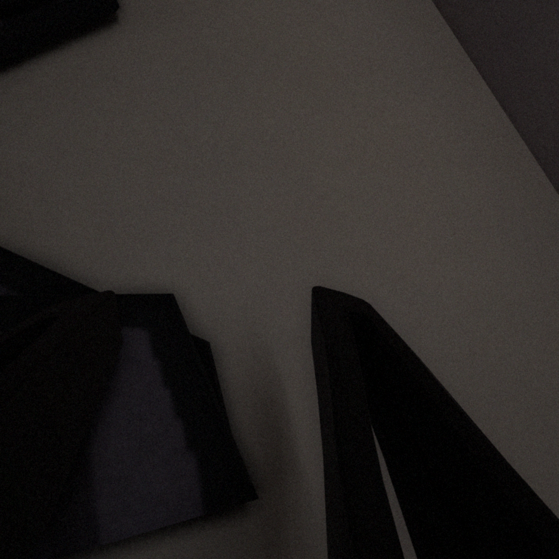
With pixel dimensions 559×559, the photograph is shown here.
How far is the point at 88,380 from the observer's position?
0.062m

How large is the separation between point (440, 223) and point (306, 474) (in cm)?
8.3

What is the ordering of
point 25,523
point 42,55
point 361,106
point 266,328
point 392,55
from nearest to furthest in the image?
point 25,523, point 266,328, point 42,55, point 361,106, point 392,55

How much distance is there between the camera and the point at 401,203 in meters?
0.140

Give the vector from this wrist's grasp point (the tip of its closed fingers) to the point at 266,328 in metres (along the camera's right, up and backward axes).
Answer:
(0.006, -0.004, -0.034)

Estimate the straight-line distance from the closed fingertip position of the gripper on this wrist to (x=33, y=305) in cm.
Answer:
3.6

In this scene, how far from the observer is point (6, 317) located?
0.083m

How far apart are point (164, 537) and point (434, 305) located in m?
0.081

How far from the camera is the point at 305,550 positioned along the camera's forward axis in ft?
0.281

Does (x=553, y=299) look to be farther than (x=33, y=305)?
Yes

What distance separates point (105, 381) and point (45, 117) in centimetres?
8.5

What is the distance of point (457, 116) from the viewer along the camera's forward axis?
0.563 feet

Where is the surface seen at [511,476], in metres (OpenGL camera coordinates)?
(0.016, -0.013, -0.033)

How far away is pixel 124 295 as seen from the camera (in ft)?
0.299

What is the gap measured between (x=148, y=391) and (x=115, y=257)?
0.036 metres

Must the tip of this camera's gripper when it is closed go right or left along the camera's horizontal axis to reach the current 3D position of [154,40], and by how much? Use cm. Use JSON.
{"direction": "left", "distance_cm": 2.9}

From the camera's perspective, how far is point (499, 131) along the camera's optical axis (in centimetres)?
17.4

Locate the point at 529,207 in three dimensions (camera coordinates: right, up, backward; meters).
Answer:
(0.080, 0.023, -0.155)

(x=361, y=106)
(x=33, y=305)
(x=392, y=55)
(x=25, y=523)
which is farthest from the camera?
(x=392, y=55)

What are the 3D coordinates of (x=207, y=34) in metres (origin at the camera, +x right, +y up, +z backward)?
(-0.024, 0.080, -0.158)

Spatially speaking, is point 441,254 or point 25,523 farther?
point 441,254

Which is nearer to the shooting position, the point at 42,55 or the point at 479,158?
the point at 42,55

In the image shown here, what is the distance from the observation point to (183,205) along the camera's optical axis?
0.119 meters

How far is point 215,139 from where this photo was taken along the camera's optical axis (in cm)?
13.4

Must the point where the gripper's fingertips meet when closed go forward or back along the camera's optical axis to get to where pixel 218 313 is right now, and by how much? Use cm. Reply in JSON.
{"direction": "forward", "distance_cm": 3.3}

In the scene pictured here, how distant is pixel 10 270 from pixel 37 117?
4.9 centimetres

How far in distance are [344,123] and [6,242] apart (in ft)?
0.334
